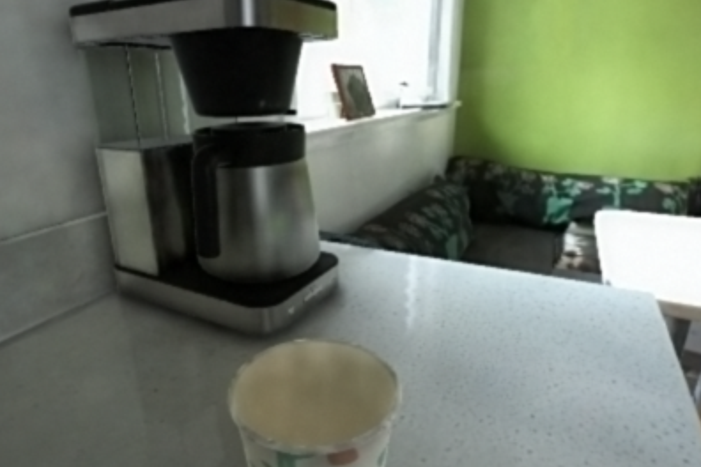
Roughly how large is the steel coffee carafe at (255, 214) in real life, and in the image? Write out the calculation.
Physical span ≈ 16.4 cm
Opposite edges: (250, 134), (260, 282)
Span in pixels = √((260 - 250)² + (282 - 134)²) = 148 px
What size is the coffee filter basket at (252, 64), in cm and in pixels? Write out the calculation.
Physical span ≈ 11.9 cm
Opposite edges: (182, 76), (296, 76)
Span in pixels = 296 - 182 = 114 px
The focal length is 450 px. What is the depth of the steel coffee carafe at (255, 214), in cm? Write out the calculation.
Distance from the camera = focal length · physical span / span in pixels = 450 · 16.4 / 148 = 49.9 cm
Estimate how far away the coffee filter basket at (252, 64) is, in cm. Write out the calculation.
Distance from the camera = focal length · physical span / span in pixels = 450 · 11.9 / 114 = 47.0 cm
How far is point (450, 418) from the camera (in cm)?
36.2
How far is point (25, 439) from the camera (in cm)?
35.0
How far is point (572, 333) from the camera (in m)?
0.479
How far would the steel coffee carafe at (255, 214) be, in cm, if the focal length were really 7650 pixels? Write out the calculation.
Distance from the camera = focal length · physical span / span in pixels = 7650 · 16.4 / 148 = 847.7 cm
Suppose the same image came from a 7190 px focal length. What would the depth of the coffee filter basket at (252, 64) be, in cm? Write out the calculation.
Distance from the camera = focal length · physical span / span in pixels = 7190 · 11.9 / 114 = 750.5 cm
